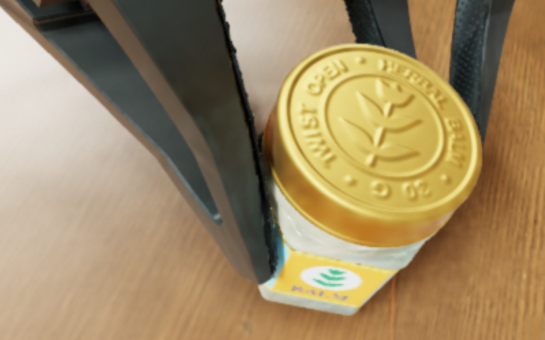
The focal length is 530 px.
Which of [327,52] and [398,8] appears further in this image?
[398,8]

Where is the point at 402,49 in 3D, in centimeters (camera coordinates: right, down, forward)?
(3.4, -3.2, 14.0)

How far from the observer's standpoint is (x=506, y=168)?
0.533ft

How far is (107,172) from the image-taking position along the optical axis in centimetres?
13.7

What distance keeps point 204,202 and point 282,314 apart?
0.035 metres

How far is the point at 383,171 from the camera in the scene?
0.089 metres

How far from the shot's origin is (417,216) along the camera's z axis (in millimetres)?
85

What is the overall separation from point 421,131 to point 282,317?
5.7 centimetres

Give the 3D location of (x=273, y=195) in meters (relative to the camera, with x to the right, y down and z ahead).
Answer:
(0.000, 0.005, 0.098)

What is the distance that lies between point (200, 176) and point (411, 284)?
63 mm

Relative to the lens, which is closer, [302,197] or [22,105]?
[302,197]

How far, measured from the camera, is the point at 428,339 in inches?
5.02

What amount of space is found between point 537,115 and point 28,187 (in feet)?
0.519

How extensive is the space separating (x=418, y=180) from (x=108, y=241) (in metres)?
0.075

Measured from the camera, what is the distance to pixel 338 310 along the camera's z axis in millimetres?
123

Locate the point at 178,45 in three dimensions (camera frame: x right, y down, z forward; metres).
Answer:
(-0.013, -0.017, 0.077)

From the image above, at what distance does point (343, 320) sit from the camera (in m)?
0.126

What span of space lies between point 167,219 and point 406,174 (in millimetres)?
66

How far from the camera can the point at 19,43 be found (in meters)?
0.153

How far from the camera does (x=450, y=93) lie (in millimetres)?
102

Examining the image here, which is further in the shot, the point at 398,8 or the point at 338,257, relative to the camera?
the point at 398,8
